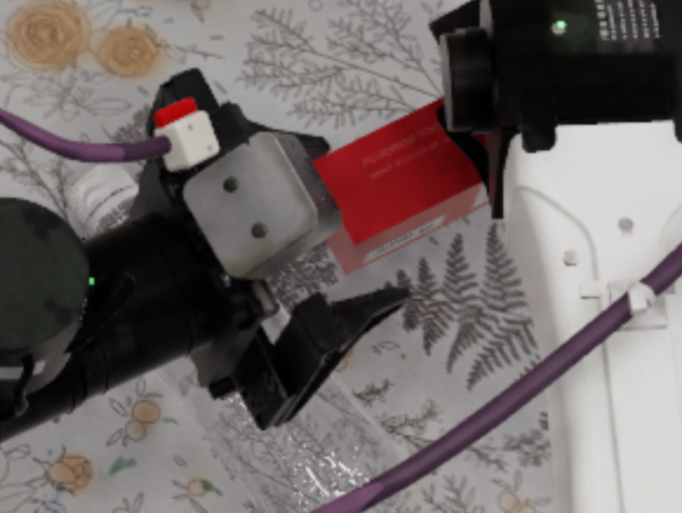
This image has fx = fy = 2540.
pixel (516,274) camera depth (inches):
47.0
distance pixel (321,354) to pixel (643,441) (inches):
9.7
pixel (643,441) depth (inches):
28.4
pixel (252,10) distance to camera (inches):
48.9
